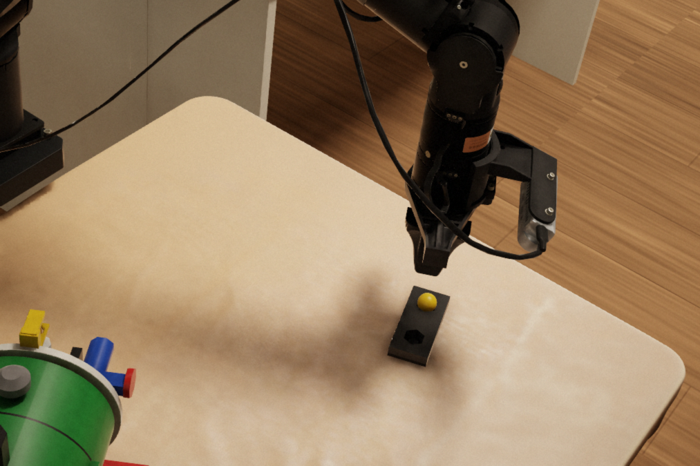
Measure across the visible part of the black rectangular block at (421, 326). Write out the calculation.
Real span ≈ 3.7 cm
Edge pixels: (400, 319), (437, 332)
Span in the image = √((437 − 400)² + (332 − 319)²) = 39 px
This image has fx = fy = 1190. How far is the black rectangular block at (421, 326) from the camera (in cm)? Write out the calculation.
Distance = focal length × real span / span in the image = 1190 × 3.7 / 39 = 112.9 cm
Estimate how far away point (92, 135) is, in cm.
191.1
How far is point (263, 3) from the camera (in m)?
1.548
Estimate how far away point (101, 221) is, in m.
1.133
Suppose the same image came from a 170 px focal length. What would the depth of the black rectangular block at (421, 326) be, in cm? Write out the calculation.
Distance = focal length × real span / span in the image = 170 × 3.7 / 39 = 16.1 cm
